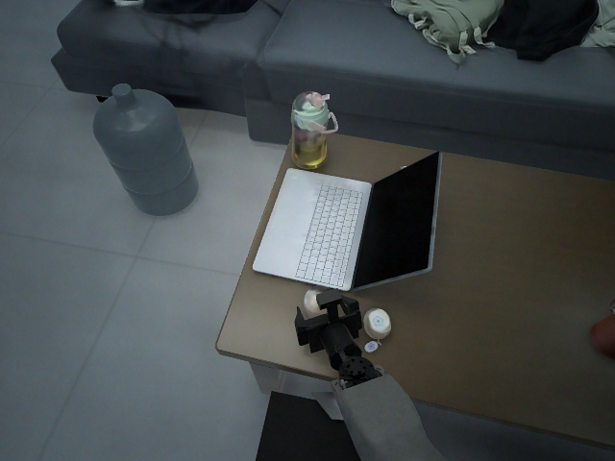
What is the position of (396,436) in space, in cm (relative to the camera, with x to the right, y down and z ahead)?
(11.8, 27.4, 55.5)

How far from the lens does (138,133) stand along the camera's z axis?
1285 millimetres

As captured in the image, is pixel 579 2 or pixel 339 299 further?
pixel 579 2

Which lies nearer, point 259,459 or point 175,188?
point 259,459

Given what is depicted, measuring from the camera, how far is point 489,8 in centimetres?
155.3

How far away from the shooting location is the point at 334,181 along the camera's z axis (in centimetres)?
112.1

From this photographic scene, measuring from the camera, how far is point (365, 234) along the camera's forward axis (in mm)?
1015

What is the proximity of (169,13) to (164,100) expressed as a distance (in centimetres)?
48.8

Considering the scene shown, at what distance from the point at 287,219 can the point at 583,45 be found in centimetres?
135.6

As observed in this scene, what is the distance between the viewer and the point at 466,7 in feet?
5.09

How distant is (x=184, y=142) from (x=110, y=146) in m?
0.25

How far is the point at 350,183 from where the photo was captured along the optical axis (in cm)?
111.7

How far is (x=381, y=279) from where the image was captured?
0.88 m

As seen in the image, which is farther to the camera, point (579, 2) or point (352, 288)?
point (579, 2)

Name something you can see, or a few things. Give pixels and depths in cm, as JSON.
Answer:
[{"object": "big water jug", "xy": [143, 140], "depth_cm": 129.5}, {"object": "silver laptop", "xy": [356, 250], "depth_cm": 100.4}, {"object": "clear bottle", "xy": [305, 136], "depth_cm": 106.7}, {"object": "white earphone case", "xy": [380, 327], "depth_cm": 88.2}]

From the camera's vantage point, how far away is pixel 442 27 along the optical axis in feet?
5.01

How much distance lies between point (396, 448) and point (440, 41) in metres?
1.46

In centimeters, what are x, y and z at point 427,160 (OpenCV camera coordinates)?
(28.1, -16.3, 98.0)
